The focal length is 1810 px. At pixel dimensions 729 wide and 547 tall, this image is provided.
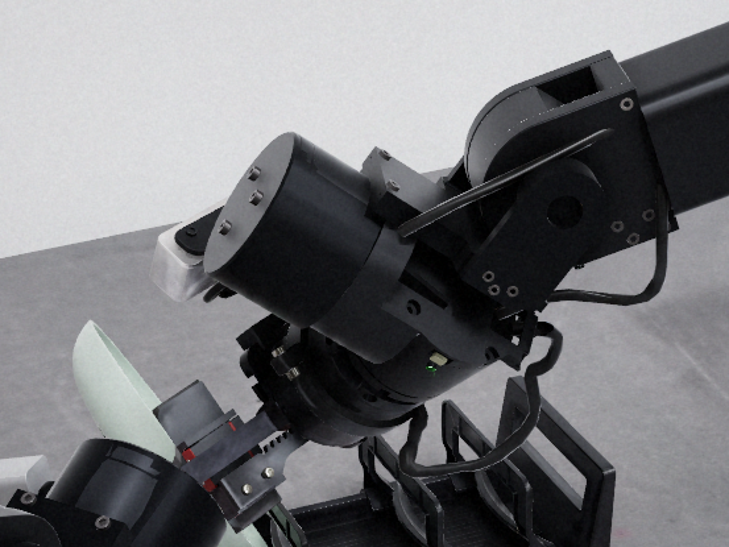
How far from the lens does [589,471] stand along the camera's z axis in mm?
1024

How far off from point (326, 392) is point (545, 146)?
14.1 cm

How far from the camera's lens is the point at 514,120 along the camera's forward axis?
0.655m

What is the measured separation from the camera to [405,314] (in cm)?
66.2

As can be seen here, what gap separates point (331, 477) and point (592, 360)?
0.242 metres

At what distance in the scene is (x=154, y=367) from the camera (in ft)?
4.149

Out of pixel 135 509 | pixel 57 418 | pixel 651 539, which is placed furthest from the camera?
pixel 57 418

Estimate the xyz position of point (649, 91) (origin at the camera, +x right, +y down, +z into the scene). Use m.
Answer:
(0.101, -0.065, 0.644)

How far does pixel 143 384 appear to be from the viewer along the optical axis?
3.430ft

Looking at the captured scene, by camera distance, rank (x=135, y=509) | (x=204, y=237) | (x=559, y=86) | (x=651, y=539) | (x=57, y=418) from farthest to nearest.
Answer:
(x=57, y=418), (x=651, y=539), (x=204, y=237), (x=559, y=86), (x=135, y=509)

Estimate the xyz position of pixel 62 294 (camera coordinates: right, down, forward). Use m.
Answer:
(-0.227, 0.016, 1.359)

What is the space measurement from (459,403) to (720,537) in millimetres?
215

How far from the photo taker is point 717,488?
3.743ft

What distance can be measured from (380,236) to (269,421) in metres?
0.124

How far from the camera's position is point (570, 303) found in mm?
1363

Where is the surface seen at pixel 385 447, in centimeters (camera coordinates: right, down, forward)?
(1.2, 9.9, 103.1)

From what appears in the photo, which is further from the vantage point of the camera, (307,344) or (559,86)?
(307,344)

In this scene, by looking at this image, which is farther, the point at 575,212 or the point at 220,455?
the point at 220,455

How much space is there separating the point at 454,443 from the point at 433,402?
0.478ft

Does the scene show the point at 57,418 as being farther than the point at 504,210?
Yes

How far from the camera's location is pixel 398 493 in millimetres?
1080

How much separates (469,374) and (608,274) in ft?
2.423

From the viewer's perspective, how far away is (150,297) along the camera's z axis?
1.358m
